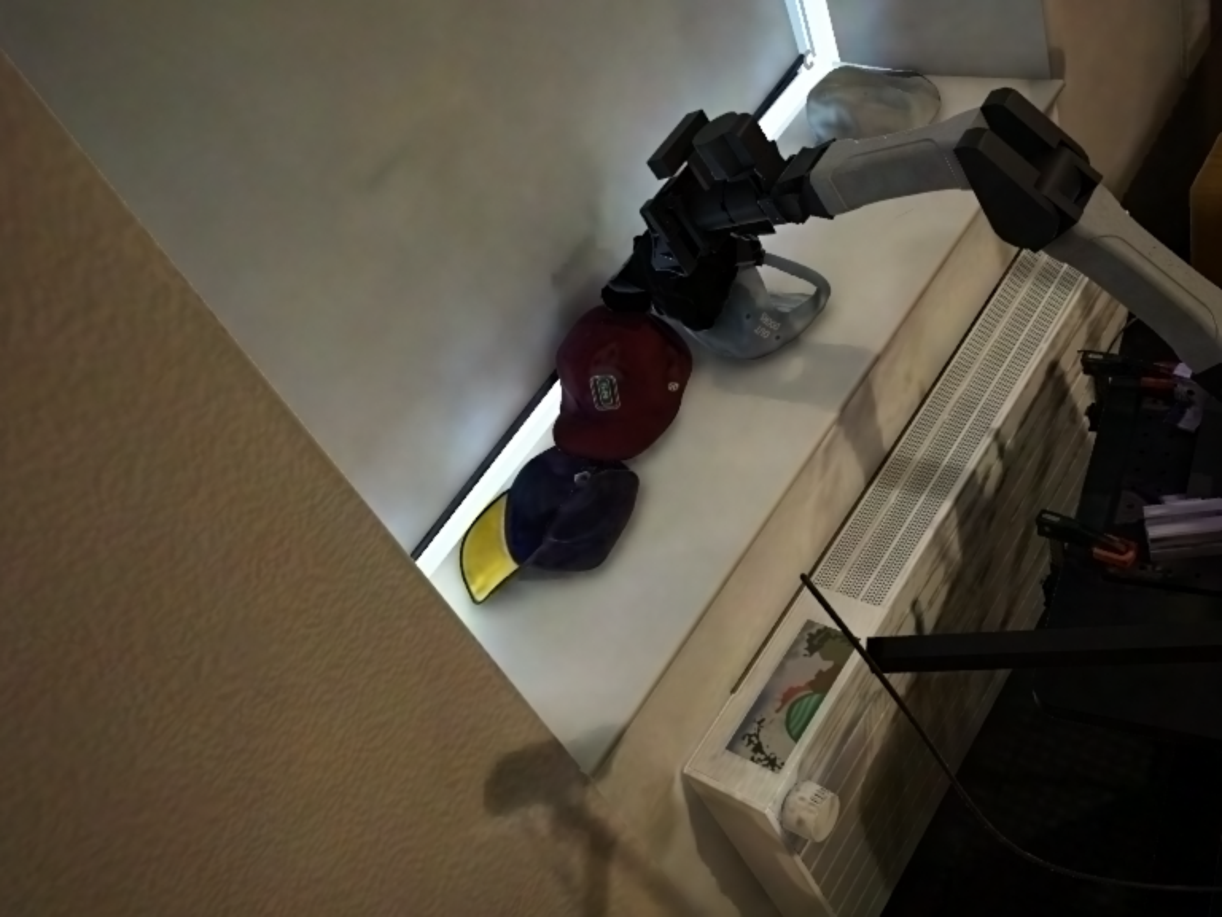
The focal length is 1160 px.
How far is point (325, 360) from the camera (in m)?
1.318
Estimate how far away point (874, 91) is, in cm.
173.3
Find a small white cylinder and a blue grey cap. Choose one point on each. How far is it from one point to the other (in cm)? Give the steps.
Small white cylinder: pixel (817, 804), depth ~ 130.3 cm
Blue grey cap: pixel (745, 333), depth ~ 151.1 cm
Gap in the image plane ~ 55.3 cm
Depth gap = 151.1 - 130.3 = 20.8 cm
Distance = sqrt(gap in the image plane**2 + depth gap**2) = sqrt(55.3**2 + 20.8**2) = 59.1 cm
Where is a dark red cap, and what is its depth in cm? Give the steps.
Pixel: (603, 409)
Opposite edges: (558, 375), (682, 398)
Size in pixels = sqrt((682 - 558)**2 + (398 - 375)**2) = 126 px
Real size ~ 17.0 cm
Distance from the camera = focal length * real size / size in pixels = 1160 * 17.0 / 126 = 156.5 cm
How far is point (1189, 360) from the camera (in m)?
1.105
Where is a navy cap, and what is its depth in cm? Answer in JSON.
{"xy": [576, 526], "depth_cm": 143.8}
